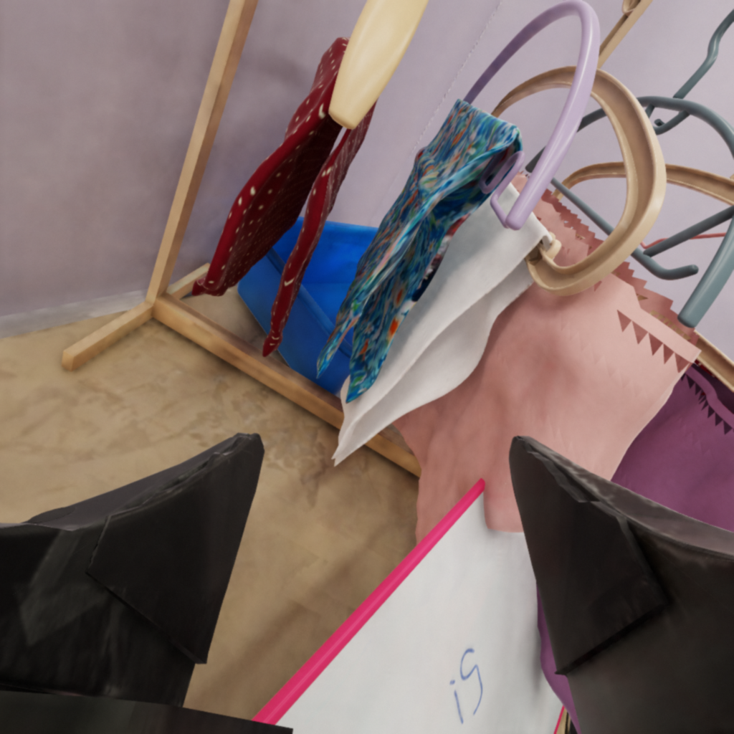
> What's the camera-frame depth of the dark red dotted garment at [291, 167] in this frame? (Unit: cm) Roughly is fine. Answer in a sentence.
From the lens, the dark red dotted garment at [291, 167] is about 28 cm away.
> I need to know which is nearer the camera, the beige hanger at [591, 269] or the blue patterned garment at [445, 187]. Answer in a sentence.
Between the blue patterned garment at [445, 187] and the beige hanger at [591, 269], the nearer to the camera turns out to be the beige hanger.
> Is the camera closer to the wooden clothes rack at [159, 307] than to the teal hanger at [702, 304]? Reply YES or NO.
NO.
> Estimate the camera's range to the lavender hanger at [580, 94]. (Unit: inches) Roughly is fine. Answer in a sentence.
The camera is separated from the lavender hanger at [580, 94] by 8 in.
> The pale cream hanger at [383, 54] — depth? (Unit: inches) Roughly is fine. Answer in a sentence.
In this image, the depth of the pale cream hanger at [383, 54] is roughly 7 in.
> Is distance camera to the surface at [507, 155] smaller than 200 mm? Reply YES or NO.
NO.
